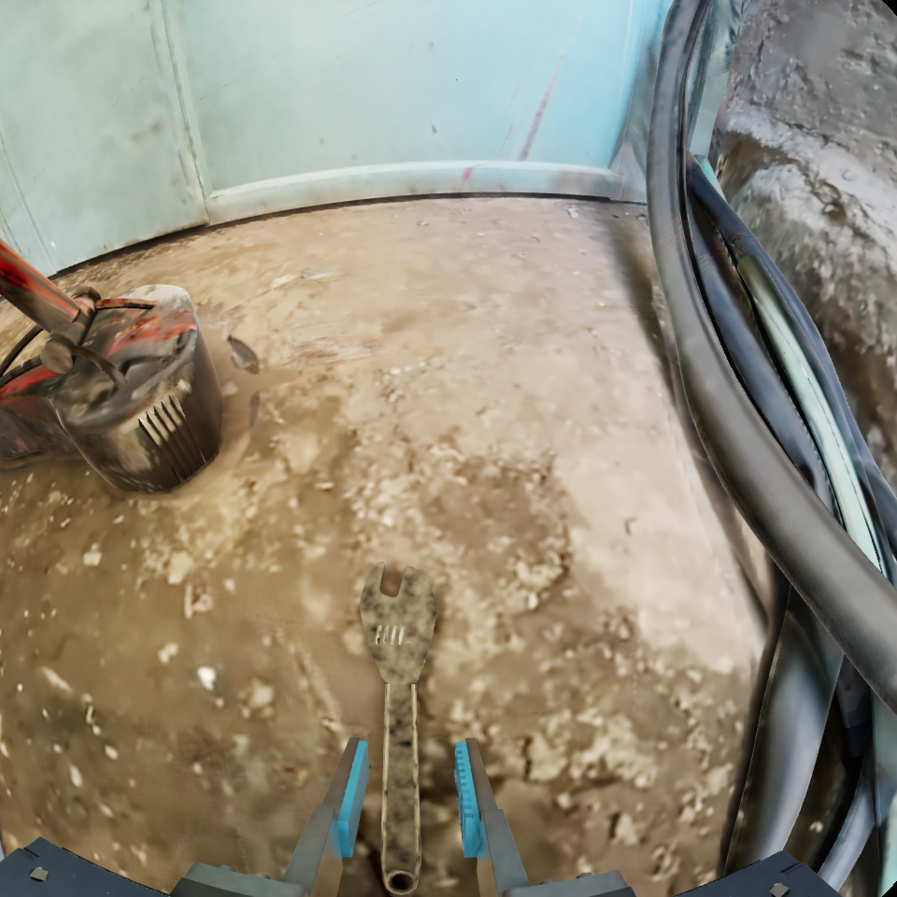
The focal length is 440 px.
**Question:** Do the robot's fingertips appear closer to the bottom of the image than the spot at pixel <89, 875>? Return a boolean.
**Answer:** False.

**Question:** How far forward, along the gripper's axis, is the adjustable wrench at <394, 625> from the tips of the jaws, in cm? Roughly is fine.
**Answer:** 5 cm.

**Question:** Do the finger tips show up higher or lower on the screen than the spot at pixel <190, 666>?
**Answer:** Lower.

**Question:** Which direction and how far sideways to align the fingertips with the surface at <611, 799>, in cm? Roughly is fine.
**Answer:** 9 cm to the right.

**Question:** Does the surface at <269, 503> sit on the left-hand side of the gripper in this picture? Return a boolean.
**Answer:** True

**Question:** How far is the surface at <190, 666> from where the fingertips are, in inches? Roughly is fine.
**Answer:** 5 in.

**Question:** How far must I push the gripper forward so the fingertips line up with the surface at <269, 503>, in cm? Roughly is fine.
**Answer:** 9 cm.

